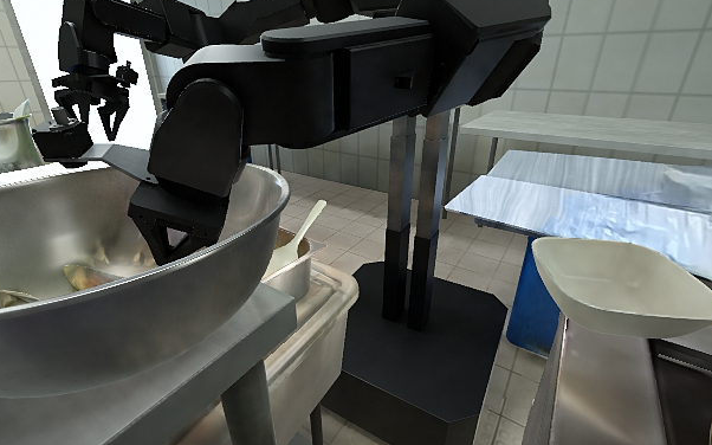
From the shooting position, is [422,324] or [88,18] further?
[422,324]

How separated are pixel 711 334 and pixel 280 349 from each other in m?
0.521

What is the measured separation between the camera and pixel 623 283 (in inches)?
16.62

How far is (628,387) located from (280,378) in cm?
41.3

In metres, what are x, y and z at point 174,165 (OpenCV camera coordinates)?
(-0.128, -0.040, 0.238)

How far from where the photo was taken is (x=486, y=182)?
132.4 cm

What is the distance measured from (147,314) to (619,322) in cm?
38.7

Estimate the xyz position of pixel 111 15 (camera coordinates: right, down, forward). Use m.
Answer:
(-0.451, -0.381, 0.618)

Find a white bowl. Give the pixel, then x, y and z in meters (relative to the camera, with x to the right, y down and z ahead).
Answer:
[630, 294], at (0.327, 0.085, 0.409)

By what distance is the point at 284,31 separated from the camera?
23.9 centimetres

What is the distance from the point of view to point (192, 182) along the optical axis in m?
0.249

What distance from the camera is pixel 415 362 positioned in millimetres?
1027

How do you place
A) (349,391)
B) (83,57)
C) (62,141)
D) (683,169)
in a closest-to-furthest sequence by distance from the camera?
(62,141), (83,57), (349,391), (683,169)

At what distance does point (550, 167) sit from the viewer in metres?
1.287

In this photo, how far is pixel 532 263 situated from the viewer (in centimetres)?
122.0

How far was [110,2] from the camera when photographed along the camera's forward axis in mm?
611

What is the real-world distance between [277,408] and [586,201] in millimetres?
1161

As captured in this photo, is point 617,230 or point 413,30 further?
point 617,230
